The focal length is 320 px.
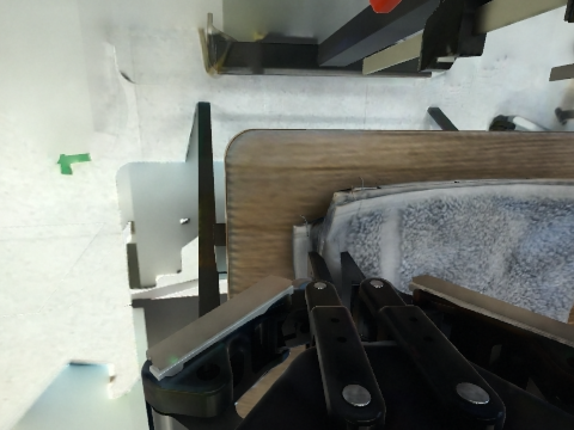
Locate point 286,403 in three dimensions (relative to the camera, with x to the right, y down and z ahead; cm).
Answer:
(0.0, 4.4, 7.5)

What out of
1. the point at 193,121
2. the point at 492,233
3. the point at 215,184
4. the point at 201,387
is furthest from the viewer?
the point at 215,184

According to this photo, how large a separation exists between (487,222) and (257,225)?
131 millimetres

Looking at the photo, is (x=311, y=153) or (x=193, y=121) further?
(x=193, y=121)

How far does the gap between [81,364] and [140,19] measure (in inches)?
37.63

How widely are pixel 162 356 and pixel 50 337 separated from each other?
3.451ft

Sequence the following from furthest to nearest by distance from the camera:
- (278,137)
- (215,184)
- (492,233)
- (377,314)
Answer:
1. (215,184)
2. (492,233)
3. (278,137)
4. (377,314)

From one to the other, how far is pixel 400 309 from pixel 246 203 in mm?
100

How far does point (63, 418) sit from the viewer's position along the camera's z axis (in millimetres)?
925

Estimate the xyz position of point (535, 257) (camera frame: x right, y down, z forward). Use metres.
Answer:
(0.152, 0.026, 0.207)

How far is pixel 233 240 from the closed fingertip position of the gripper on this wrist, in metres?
0.053

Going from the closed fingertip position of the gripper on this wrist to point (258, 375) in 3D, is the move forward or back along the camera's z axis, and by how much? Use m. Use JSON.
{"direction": "back", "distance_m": 0.062}

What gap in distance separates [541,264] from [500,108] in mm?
1017

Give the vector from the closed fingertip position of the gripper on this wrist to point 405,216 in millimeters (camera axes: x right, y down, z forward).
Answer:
(44, -28, 6)

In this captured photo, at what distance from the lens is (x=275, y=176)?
17.5 centimetres

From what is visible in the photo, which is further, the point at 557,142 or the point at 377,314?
the point at 557,142

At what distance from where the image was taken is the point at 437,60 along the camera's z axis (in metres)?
0.252

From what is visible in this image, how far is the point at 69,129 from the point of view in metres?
0.740

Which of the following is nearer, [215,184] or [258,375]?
[258,375]

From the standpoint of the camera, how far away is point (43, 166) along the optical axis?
2.444 ft

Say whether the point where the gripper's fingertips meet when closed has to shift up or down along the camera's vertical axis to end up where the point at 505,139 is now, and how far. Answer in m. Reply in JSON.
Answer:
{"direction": "up", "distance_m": 0.076}

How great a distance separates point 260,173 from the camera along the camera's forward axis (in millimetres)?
172

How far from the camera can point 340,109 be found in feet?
2.940

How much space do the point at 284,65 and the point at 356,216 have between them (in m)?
0.725

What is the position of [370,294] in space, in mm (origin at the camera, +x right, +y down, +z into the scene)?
(30, 29, 119)

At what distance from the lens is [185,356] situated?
0.082 m

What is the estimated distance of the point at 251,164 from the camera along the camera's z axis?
170mm
